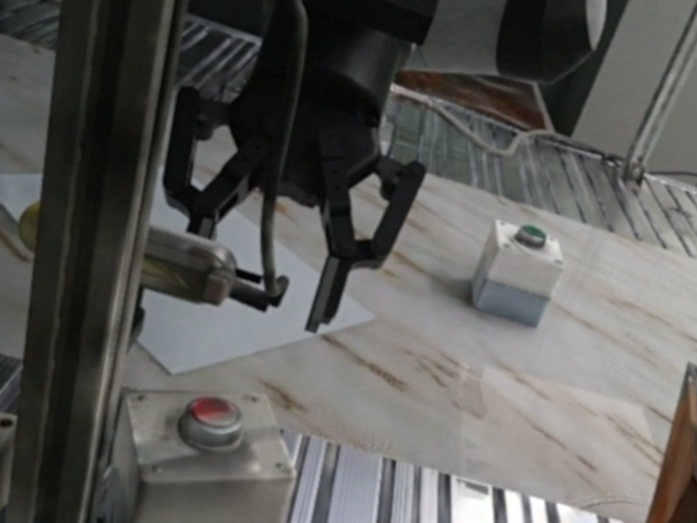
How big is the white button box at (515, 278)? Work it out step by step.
True size ≈ 9.2 cm
Edges: (502, 317), (535, 226)
Size in pixels = √((535 - 502)² + (317 - 226)²) = 97 px
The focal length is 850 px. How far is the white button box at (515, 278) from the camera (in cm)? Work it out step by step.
Depth = focal length · true size / size in pixels = 850 · 9.2 / 97 = 80.6 cm
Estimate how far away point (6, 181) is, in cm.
72.5
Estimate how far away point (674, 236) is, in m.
1.239
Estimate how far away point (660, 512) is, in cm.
46.4
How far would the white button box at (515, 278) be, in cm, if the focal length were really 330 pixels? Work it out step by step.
Depth = focal length · true size / size in pixels = 330 · 9.2 / 97 = 31.3 cm
